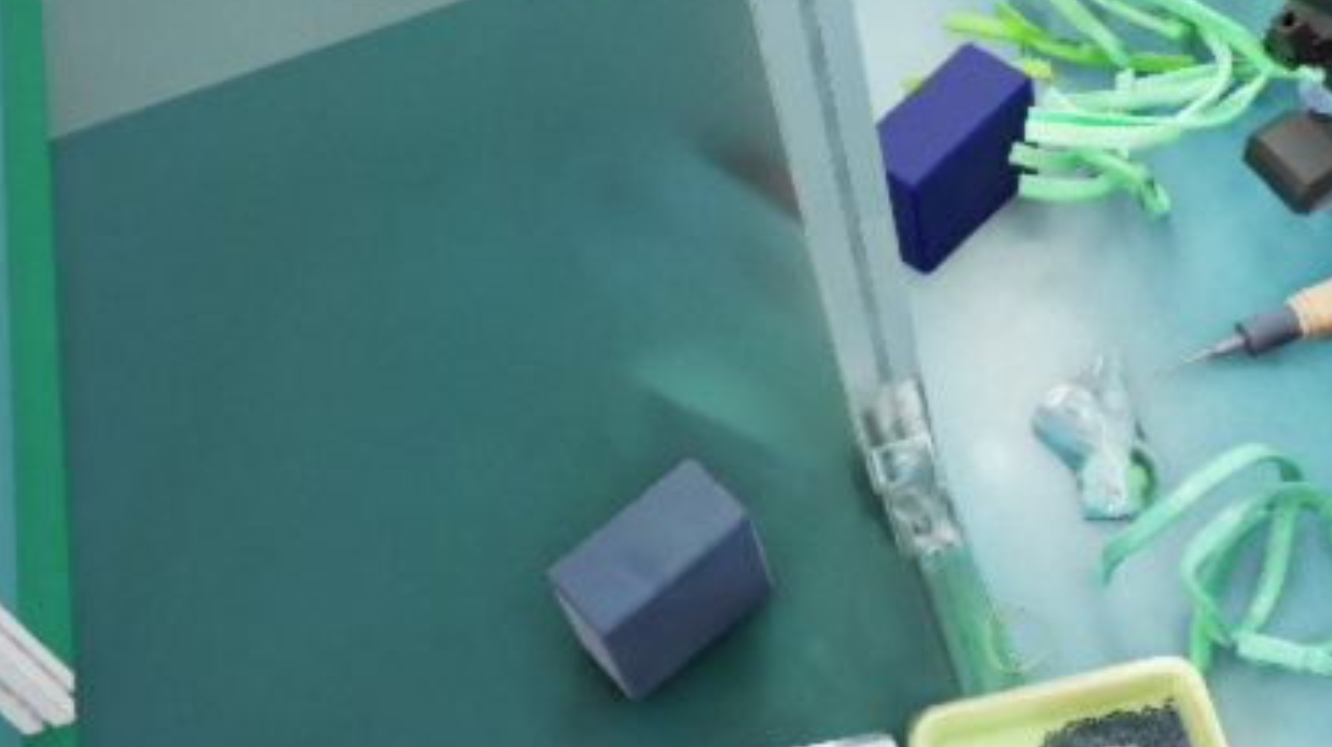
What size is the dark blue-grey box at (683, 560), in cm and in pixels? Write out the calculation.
Real span: about 14.0 cm
Edge pixels: (584, 643), (746, 510)
Span in pixels = sqrt((746 - 584)^2 + (643 - 510)^2) = 210 px
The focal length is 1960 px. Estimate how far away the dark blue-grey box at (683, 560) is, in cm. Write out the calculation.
Depth = focal length * real span / span in pixels = 1960 * 14.0 / 210 = 130.7 cm
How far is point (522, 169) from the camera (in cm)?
160.4
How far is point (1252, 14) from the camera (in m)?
1.47
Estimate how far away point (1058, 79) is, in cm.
149.2
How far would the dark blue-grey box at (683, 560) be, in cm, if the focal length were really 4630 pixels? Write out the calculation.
Depth = focal length * real span / span in pixels = 4630 * 14.0 / 210 = 308.7 cm
